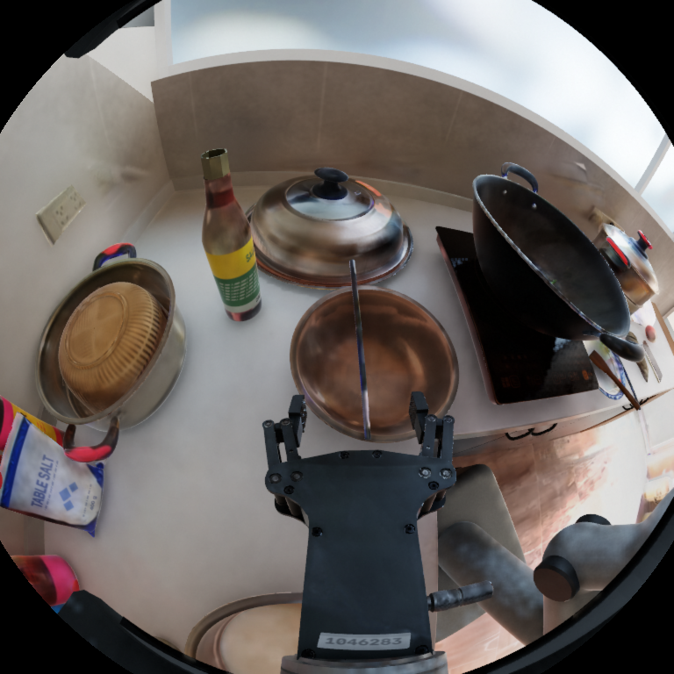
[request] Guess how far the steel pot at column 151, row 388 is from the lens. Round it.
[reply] The depth is 26 centimetres.
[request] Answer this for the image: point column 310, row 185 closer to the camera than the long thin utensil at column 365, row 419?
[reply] no
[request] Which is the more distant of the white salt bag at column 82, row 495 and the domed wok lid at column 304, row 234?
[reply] The more distant is the domed wok lid.
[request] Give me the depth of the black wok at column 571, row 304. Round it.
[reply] 22 centimetres from the camera.
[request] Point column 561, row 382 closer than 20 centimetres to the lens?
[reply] no
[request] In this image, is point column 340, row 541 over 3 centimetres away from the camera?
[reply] yes
